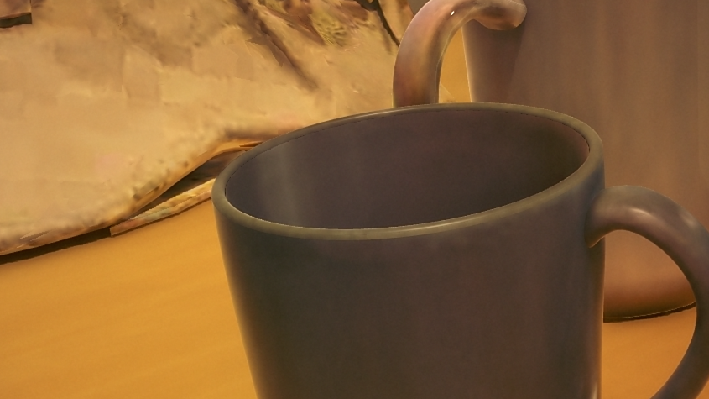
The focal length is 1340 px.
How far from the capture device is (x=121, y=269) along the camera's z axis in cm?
51.0

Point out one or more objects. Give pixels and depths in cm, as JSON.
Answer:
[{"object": "grey mug", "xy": [492, 291], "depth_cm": 27.0}]

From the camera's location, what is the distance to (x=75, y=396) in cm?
41.3

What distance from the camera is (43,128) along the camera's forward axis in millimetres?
545

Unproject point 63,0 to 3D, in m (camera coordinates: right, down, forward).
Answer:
(-0.125, -0.085, 0.574)

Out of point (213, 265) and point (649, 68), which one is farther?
point (213, 265)

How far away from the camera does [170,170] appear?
1.837ft

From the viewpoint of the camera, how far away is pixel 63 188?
0.538m

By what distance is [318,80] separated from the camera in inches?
24.00

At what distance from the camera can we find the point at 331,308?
0.271 m

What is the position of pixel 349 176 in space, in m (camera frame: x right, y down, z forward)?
(-0.001, -0.006, 0.343)

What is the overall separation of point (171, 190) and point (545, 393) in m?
0.320

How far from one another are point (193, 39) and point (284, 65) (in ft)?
0.149

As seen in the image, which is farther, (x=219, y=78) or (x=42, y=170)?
(x=219, y=78)

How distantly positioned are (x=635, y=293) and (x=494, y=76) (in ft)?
0.259

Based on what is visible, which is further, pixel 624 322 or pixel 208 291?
pixel 208 291

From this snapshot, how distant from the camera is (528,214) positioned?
26.8 cm

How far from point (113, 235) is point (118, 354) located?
0.382ft
